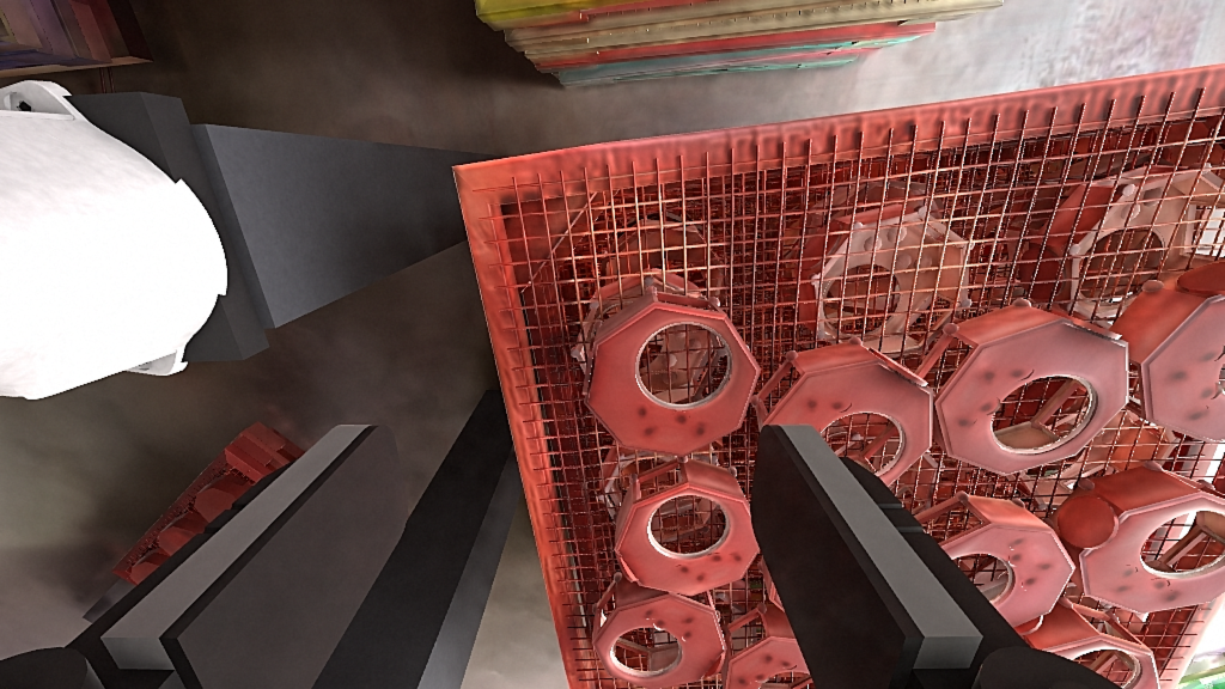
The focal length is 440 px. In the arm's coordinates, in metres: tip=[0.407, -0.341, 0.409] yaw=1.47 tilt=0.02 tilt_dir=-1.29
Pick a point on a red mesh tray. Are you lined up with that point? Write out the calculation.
Red mesh tray: at (532, 223)
Spot straight below the gripper: (614, 216)
Offset right in the picture ≈ -0.058 m
Offset up in the picture ≈ 0.011 m
Picture right, in the arm's axes = (cos(yaw), sin(yaw)) = (cos(1.47), sin(1.47)) = (0.101, 0.995)
Picture up, in the arm's axes = (-sin(yaw), cos(yaw)) = (-0.995, 0.101)
Move = offset right * picture right + offset up * picture up = -0.058 * (0.101, 0.995) + 0.011 * (-0.995, 0.101) = (-0.017, -0.057) m
Goal = tip + move = (0.407, -0.341) + (-0.017, -0.057) = (0.390, -0.398) m
Distance to move = sqrt((-0.017)^2 + (-0.057)^2) = 0.059 m
Lined up (within 0.02 m)? 0.059 >= 0.02, so no
